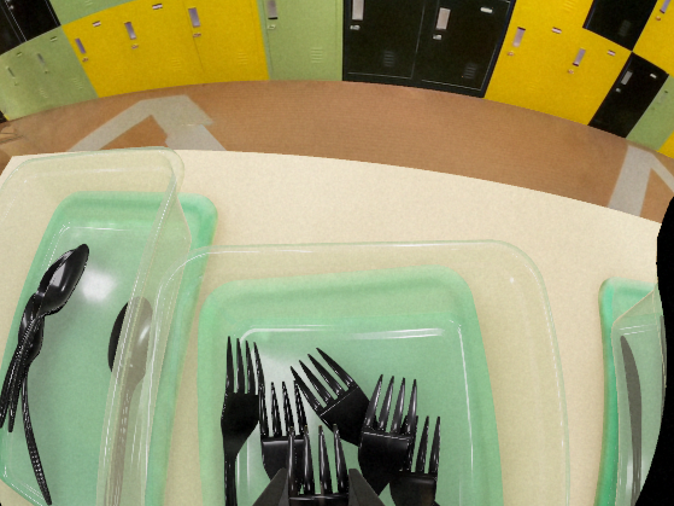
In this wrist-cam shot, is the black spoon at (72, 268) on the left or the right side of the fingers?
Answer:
left
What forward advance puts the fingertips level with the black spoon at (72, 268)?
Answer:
about 81 millimeters
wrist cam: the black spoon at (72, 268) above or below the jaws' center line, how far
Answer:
up: 65 millimeters
